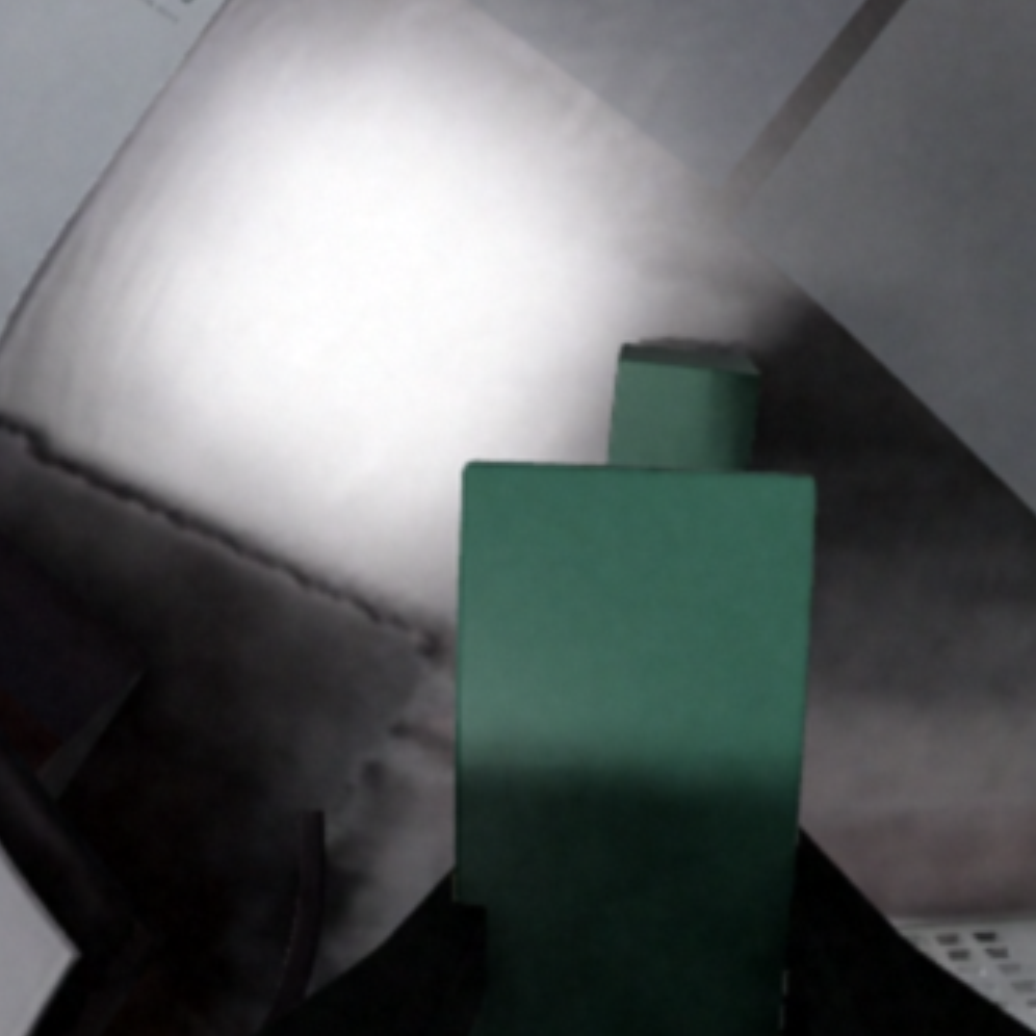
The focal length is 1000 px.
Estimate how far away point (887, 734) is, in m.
0.26
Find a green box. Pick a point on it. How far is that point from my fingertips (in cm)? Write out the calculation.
Where the fingertips would meet: pixel (638, 860), depth ≈ 11.2 cm
Green box: pixel (659, 931), depth ≈ 8.6 cm
Ahead = object depth − fingertip depth = 8.6 − 11.2 = -2.6 cm
Right of the fingertips ≈ 0.2 cm
Down from the fingertips ≈ -0.2 cm
Straight-line distance = √(ahead² + right² + down²) = √((-2.6)² + 0.2² + (-0.2)²) = 2.6 cm
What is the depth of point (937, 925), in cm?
27.9
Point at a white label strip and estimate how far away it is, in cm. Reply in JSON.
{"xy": [107, 42], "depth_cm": 20.5}
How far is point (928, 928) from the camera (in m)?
0.28
